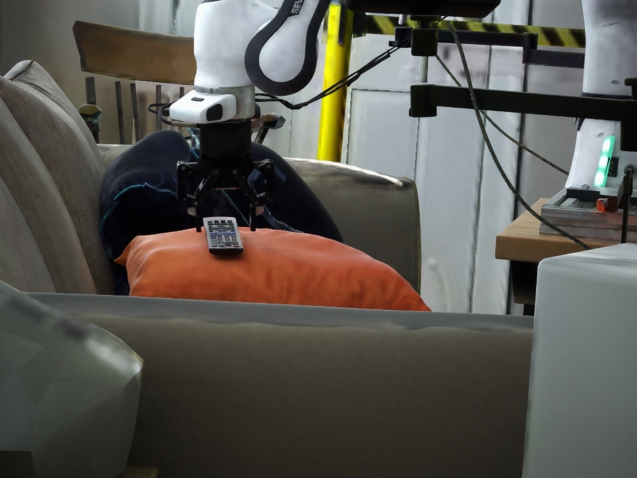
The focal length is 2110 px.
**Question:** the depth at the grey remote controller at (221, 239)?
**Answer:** about 3.05 meters

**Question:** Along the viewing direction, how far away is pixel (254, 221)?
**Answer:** about 3.10 meters

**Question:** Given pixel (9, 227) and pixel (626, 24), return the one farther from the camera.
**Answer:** pixel (626, 24)

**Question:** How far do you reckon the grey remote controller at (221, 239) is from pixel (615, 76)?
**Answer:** about 0.61 meters

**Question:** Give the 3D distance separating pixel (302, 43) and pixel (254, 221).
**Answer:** about 0.31 meters

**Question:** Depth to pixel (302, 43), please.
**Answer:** about 2.91 meters

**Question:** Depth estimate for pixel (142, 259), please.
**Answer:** about 3.05 meters

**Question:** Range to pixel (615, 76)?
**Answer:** about 2.99 meters

